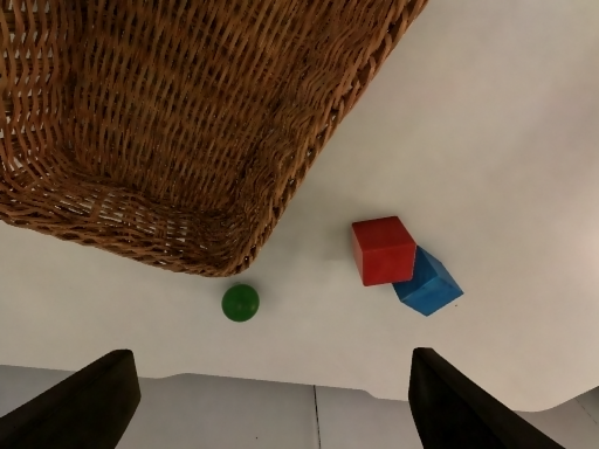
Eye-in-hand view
Query: Compute the depth difference, the green ball at (242,295) minus the brown wicker basket at (370,38). In millimetres, please.
Result: ~156 mm
Query: How far off is the blue cube at (439,283) from the red cube at (387,239) (millimetres)?
Result: ~80 mm
Query: Is the surface at (11,143) less than 70 mm out from the lens? True or false?
Result: false
Query: Can you tell me which is farther away, the blue cube at (439,283) or the surface at (548,244)?
Result: the surface at (548,244)
